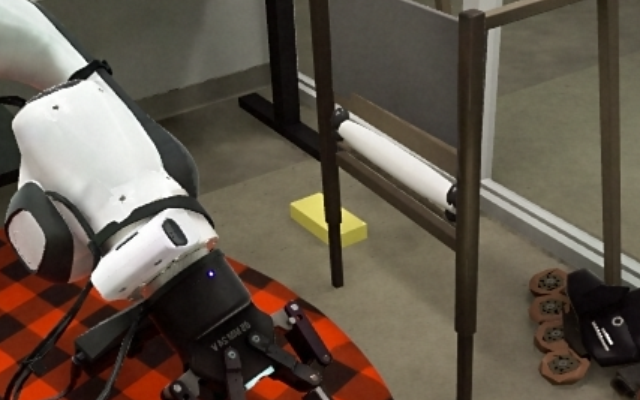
Checking pixel <320, 259> against pixel <457, 44>, the one with less depth is pixel <457, 44>.
As far as I can tell, pixel <469, 379> is 184 centimetres from the camera.
Relative to the camera, pixel <360, 68> sits at a depth of 187 centimetres.
